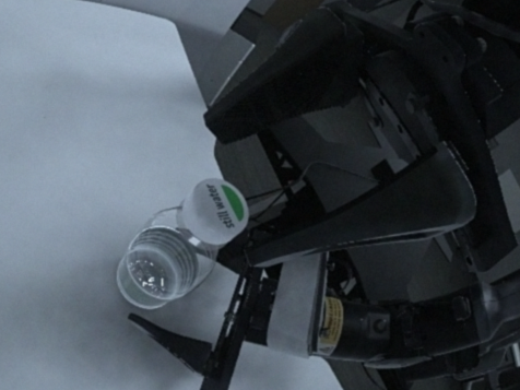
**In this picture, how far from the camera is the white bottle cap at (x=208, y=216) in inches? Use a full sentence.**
From where the picture was taken, the white bottle cap at (x=208, y=216) is about 4.3 inches away.

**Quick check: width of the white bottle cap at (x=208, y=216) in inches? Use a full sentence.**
The estimated width of the white bottle cap at (x=208, y=216) is 1.2 inches.

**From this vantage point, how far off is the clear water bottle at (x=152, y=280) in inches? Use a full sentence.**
In this image, the depth of the clear water bottle at (x=152, y=280) is roughly 5.3 inches.

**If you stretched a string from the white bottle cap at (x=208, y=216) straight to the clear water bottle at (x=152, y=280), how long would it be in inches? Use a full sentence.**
The white bottle cap at (x=208, y=216) and the clear water bottle at (x=152, y=280) sit about 2.8 inches from each other.

